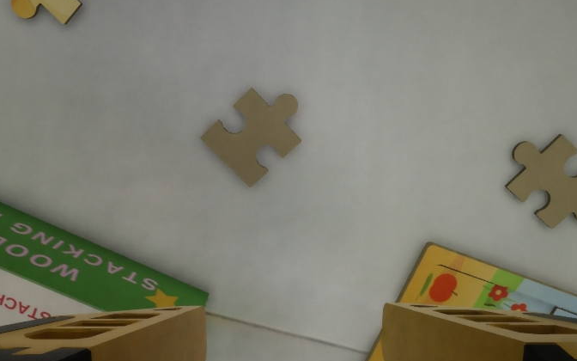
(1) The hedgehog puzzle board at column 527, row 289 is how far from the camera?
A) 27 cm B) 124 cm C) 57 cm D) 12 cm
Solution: A
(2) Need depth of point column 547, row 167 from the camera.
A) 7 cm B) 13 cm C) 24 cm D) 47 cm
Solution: C
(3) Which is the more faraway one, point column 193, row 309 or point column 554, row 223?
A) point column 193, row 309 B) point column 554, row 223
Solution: B
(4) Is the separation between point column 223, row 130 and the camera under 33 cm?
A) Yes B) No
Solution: A
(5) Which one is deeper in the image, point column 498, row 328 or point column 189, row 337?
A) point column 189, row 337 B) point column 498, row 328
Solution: A
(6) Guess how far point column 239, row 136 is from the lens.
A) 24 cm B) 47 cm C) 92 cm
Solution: A
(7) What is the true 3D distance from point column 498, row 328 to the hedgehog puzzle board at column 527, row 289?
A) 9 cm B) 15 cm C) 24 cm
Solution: C
